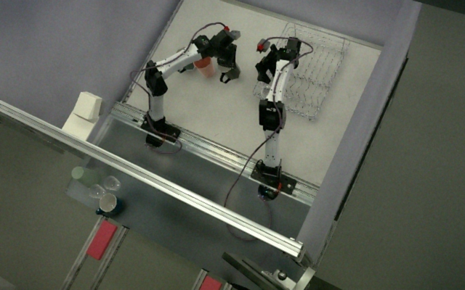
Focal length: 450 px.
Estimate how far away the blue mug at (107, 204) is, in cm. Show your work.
Physical size ~ 9.8 cm
Opposite edges: (99, 204), (121, 204)
Size in pixels = 121 - 99 = 22 px
Depth = focal length * physical size / size in pixels = 450 * 9.8 / 22 = 200.5 cm
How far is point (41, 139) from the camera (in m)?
2.885
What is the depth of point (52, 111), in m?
1.916
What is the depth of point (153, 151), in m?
2.148
